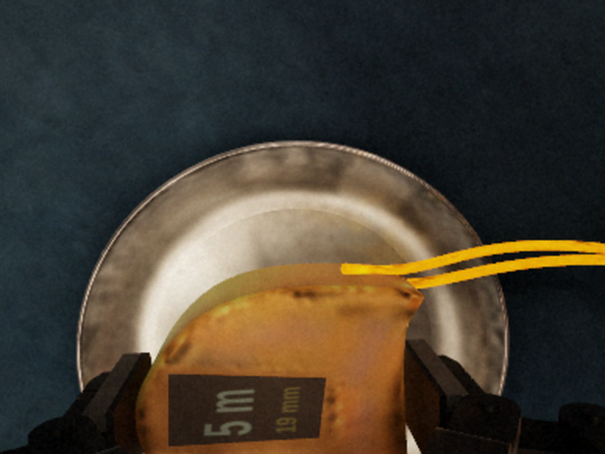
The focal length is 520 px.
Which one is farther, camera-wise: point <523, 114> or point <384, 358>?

point <523, 114>

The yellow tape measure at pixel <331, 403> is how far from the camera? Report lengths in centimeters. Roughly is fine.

~13 cm

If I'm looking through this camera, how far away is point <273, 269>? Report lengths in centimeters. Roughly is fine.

~15 cm

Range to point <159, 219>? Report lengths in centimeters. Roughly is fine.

~16 cm

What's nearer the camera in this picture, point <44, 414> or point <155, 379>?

point <155, 379>

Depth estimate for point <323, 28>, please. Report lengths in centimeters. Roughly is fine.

~16 cm

